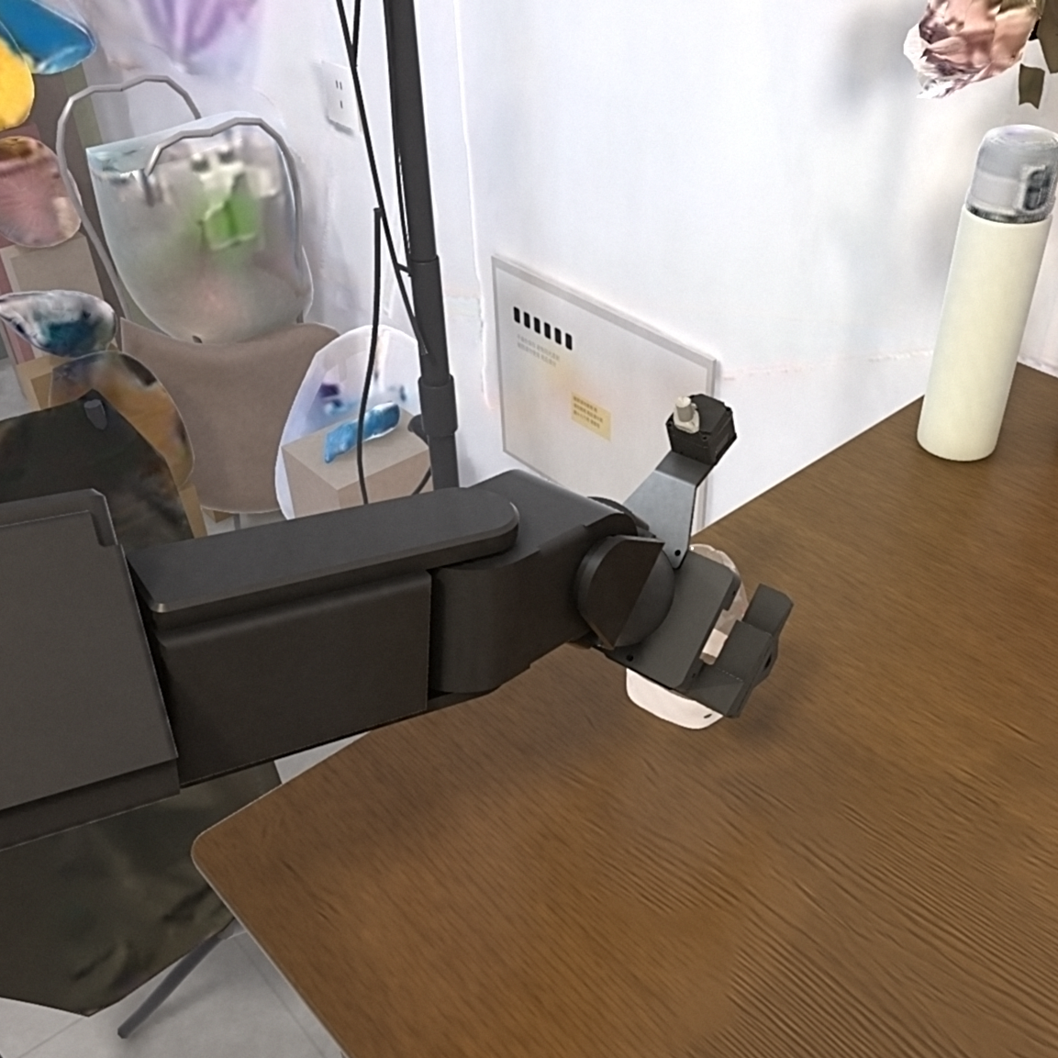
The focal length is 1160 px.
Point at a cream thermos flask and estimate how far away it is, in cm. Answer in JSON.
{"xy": [956, 382], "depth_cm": 87.7}
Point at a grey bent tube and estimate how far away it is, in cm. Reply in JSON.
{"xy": [61, 132], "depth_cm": 191.2}
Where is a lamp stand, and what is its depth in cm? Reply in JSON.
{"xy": [406, 120], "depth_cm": 101.3}
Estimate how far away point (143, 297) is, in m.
1.827
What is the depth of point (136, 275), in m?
1.788
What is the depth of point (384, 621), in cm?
42.4
